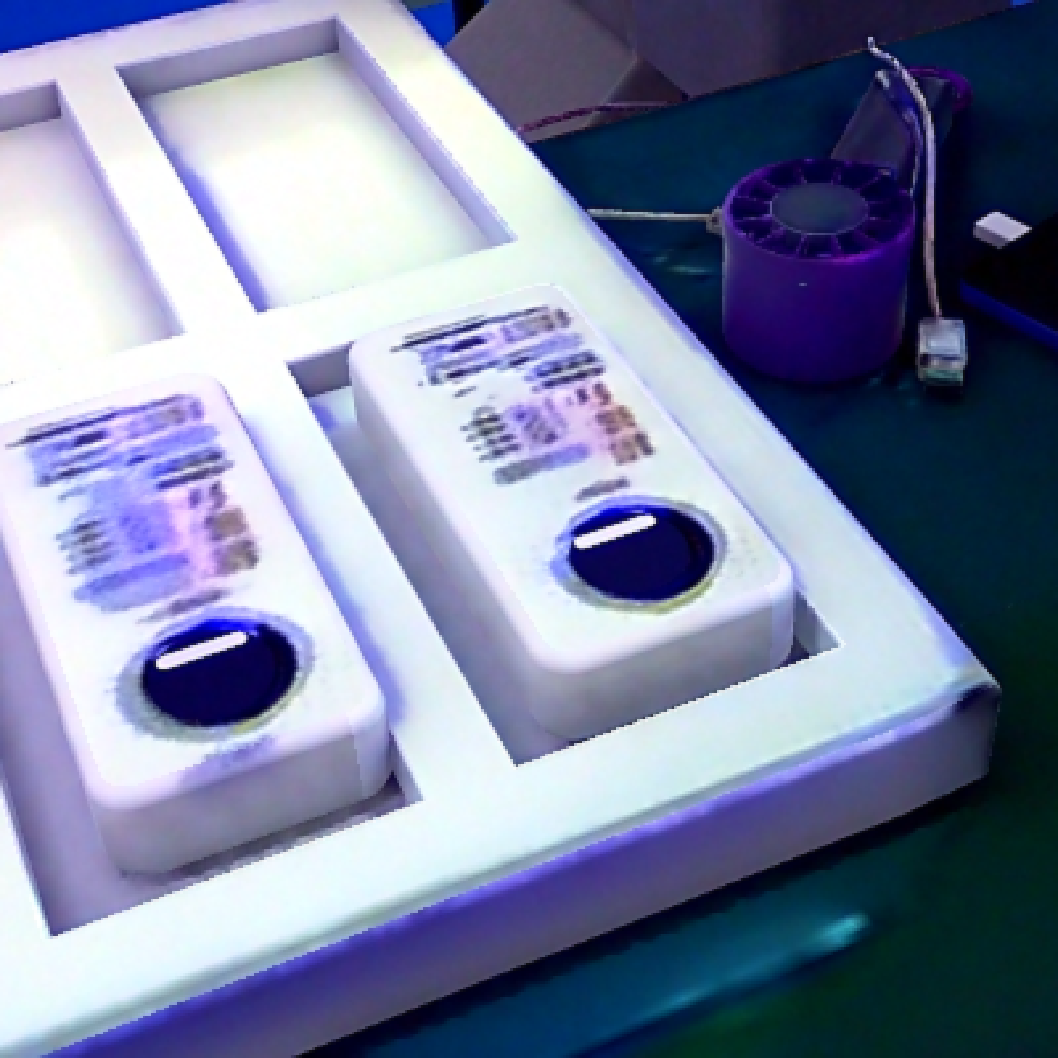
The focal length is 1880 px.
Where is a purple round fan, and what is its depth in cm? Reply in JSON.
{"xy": [834, 313], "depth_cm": 56.7}
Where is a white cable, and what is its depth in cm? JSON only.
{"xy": [945, 371], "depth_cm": 57.7}
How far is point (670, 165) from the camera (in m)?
0.688
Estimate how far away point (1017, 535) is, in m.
0.532
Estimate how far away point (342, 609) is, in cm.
47.3
